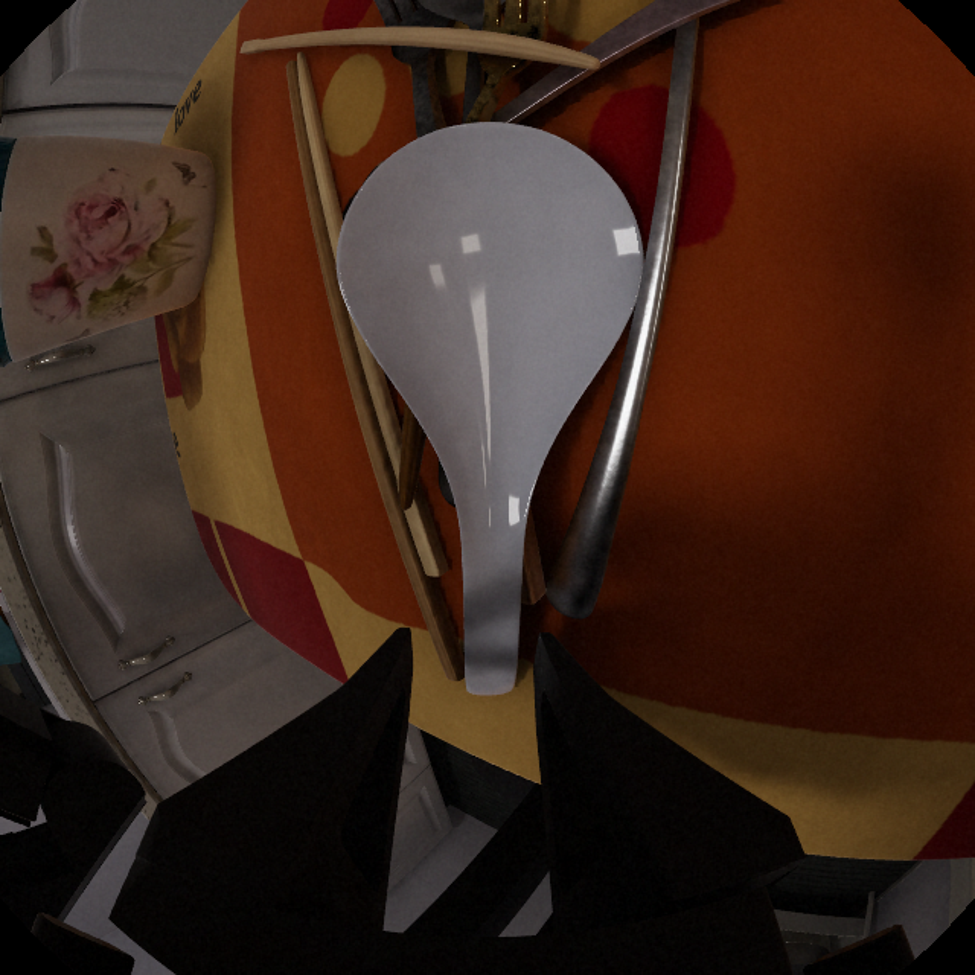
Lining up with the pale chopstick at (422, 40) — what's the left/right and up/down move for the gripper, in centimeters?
1 to the left / 15 up

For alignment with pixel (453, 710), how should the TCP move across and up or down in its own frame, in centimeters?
1 to the left / 6 down

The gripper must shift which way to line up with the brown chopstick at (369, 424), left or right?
left

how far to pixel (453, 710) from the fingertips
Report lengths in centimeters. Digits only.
7

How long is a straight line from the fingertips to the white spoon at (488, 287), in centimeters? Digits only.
8

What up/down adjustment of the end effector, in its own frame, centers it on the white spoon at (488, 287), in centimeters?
8 up

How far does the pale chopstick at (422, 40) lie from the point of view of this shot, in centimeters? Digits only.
7

